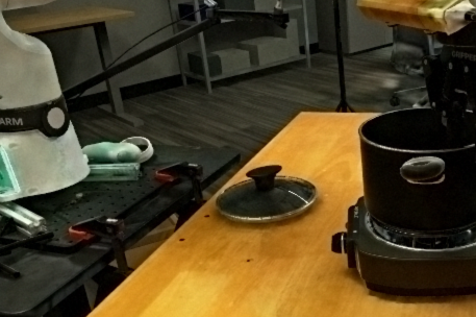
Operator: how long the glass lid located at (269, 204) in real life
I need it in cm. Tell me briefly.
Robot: 16.5 cm end to end.
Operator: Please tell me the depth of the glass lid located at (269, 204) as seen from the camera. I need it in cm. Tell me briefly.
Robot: 93.5 cm or so.
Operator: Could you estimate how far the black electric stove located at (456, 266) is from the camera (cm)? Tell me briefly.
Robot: Close to 67.9 cm.
